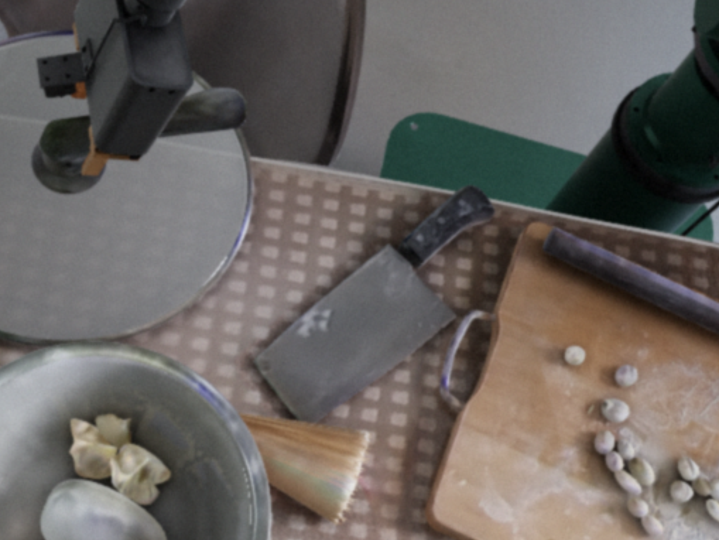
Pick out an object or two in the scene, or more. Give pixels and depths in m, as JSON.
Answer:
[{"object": "cleaver", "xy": [393, 323], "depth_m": 0.978}, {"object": "straw brush", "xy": [317, 482], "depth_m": 0.864}]

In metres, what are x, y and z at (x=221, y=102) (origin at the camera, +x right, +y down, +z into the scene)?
(-0.117, -0.141, 0.934)

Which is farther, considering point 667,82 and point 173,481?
point 667,82

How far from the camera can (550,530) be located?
92.2cm

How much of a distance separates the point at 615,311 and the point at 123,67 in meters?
0.50

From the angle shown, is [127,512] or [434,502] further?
[434,502]

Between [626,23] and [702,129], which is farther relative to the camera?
[626,23]

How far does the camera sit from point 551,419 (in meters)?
0.96

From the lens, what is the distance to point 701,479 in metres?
0.96

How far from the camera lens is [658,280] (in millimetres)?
1011

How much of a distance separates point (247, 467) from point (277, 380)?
4.86 inches

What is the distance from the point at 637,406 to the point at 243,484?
35.9 cm

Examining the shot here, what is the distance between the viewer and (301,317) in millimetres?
963

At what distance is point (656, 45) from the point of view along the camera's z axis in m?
2.16

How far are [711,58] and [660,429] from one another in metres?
0.34

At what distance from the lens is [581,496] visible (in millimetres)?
940

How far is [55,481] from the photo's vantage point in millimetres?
867

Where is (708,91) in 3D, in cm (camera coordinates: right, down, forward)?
(32.7, -16.9, 108.7)
